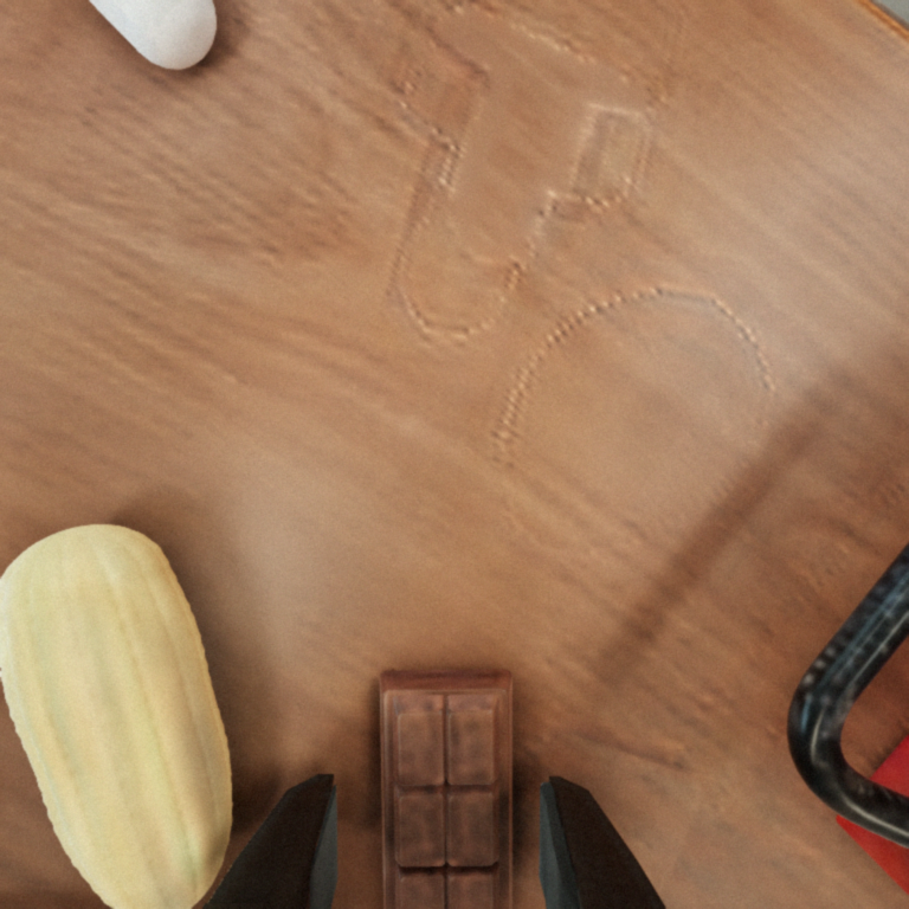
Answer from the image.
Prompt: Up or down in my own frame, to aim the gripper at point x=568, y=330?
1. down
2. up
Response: 2

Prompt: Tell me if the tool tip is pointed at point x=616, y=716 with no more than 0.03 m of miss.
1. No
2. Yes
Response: 1

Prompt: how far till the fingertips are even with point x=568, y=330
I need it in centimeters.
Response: 0.8 cm

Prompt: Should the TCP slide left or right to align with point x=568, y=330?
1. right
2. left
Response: 1

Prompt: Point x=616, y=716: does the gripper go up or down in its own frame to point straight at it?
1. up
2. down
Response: 1

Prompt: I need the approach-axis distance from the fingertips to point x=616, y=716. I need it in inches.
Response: 0.3 in

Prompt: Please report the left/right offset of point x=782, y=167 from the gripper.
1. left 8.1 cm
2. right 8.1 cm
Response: 2

